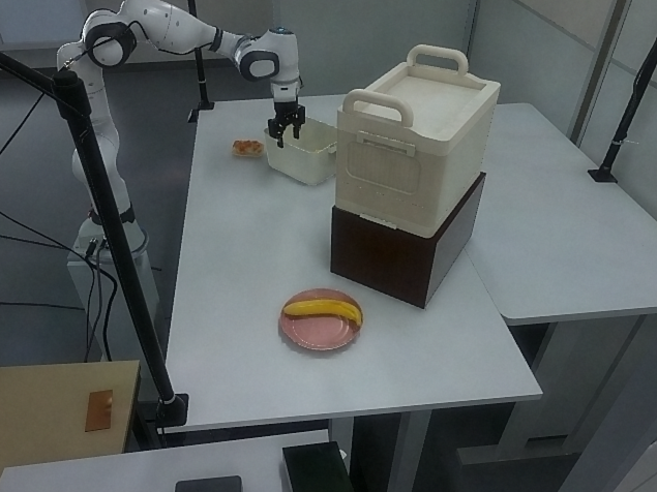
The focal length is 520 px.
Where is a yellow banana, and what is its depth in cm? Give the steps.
Pixel: (330, 307)
Edges: (290, 304), (360, 314)
Size in the image = √((360 - 290)² + (314 - 304)²) = 71 px
Real size ≈ 16.9 cm
Distance = focal length · real size / size in the image = 520 · 16.9 / 71 = 123.8 cm
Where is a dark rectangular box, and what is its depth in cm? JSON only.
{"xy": [333, 491], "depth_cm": 91.8}
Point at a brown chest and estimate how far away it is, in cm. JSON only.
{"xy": [427, 259], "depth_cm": 117.8}
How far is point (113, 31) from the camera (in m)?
1.238
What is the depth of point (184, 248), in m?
1.480
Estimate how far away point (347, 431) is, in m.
1.202
